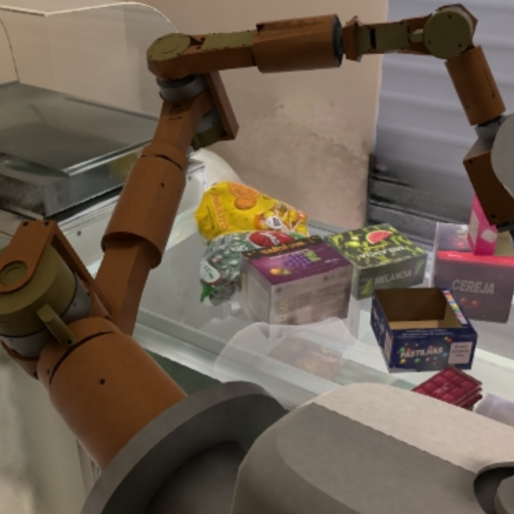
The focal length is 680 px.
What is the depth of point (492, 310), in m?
1.031
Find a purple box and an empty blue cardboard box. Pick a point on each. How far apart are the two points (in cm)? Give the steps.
Purple box: at (303, 294), depth ≈ 97.8 cm
Empty blue cardboard box: at (420, 335), depth ≈ 90.4 cm
Difference across the image ≈ 16.2 cm
Depth difference = 97.8 − 90.4 = 7.4 cm
Straight-line distance = √(difference across the image² + depth difference²) = √(16.2² + 7.4²) = 17.8 cm
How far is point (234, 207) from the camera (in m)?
1.203
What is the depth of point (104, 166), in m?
1.206
